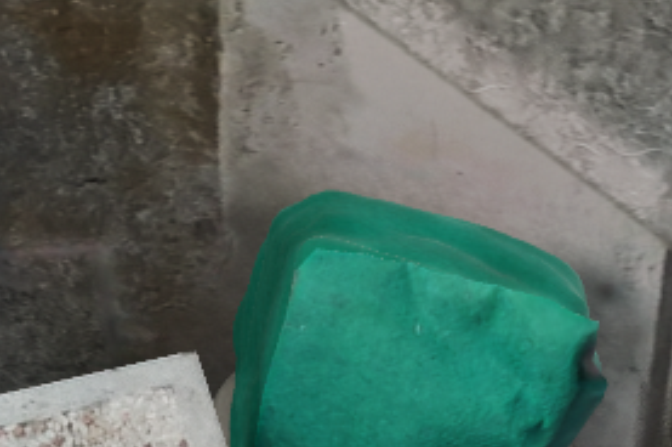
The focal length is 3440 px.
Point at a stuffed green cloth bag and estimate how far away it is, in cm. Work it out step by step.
Location: (440, 385)
Opposite edges: (231, 408), (596, 408)
Size in pixels = 596 - 231 = 365 px
Physical size: about 32.1 cm
Depth = focal length * physical size / size in pixels = 3440 * 32.1 / 365 = 302.5 cm
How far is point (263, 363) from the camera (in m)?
2.886
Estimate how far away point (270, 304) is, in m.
2.922
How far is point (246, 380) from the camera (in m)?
2.993
